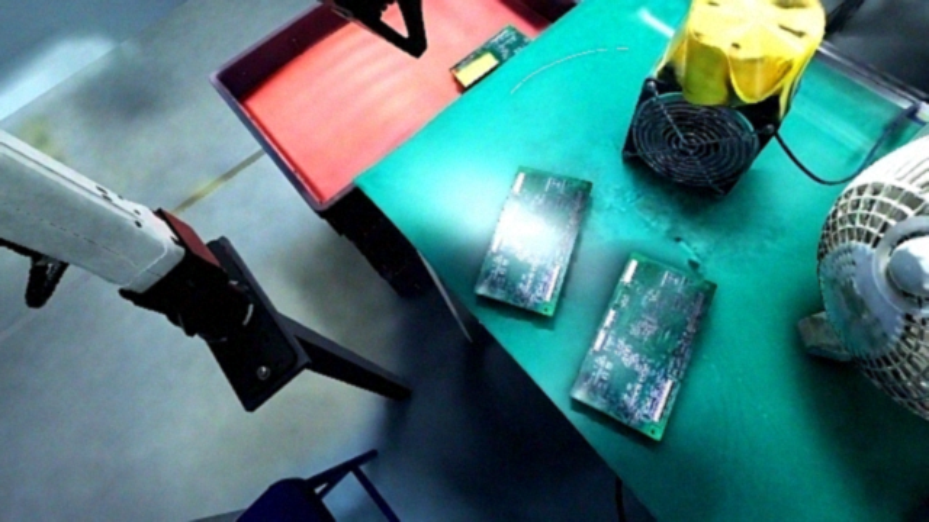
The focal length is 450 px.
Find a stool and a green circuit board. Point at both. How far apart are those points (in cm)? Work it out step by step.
Stool: pixel (295, 506), depth ≈ 71.2 cm
Green circuit board: pixel (664, 302), depth ≈ 44.5 cm
Gap across the image ≈ 58.2 cm
Depth gap = 71.2 − 44.5 = 26.7 cm
Straight-line distance = √(gap across the image² + depth gap²) = √(58.2² + 26.7²) = 64.0 cm
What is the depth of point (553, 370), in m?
0.451
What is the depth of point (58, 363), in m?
1.376
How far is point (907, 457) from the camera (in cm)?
38.2
